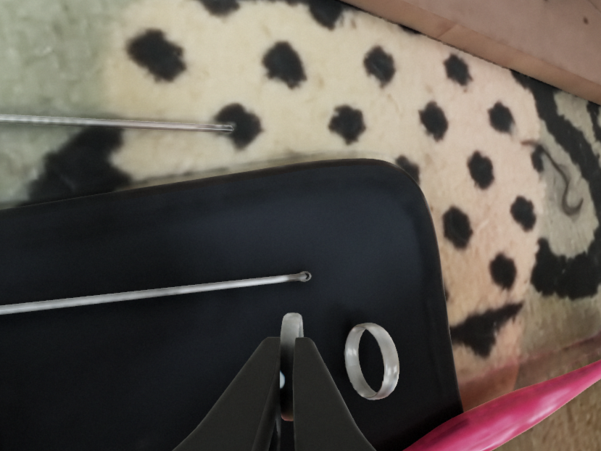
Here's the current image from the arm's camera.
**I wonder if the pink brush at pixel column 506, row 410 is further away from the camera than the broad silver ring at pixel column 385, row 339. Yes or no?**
yes

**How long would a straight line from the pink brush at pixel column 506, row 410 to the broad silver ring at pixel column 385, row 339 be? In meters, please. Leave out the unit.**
0.06

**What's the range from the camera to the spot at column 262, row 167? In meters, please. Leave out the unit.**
0.15

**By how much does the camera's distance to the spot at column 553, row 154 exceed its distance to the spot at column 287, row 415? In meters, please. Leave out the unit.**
0.13

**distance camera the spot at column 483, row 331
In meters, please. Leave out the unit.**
0.18

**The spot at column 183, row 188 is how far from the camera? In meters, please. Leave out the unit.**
0.12

